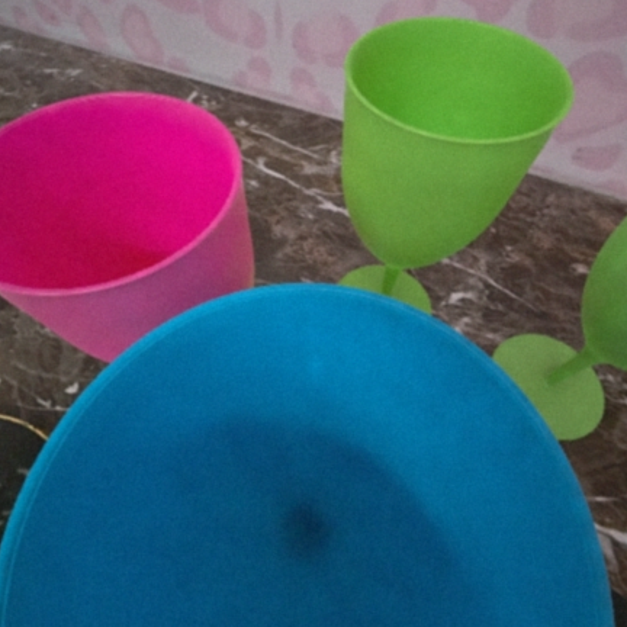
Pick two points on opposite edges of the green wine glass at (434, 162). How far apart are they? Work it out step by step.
Real size ≈ 7.5 cm
Opposite edges: (344, 100), (502, 208)
Size in pixels = √((502 − 344)² + (208 − 100)²) = 191 px
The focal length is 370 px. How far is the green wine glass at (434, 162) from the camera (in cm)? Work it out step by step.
Distance = focal length × real size / size in pixels = 370 × 7.5 / 191 = 14.5 cm
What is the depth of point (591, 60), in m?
0.305
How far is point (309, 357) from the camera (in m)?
0.095
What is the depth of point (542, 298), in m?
0.286
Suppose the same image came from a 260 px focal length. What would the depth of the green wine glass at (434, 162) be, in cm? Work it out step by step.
Distance = focal length × real size / size in pixels = 260 × 7.5 / 191 = 10.2 cm
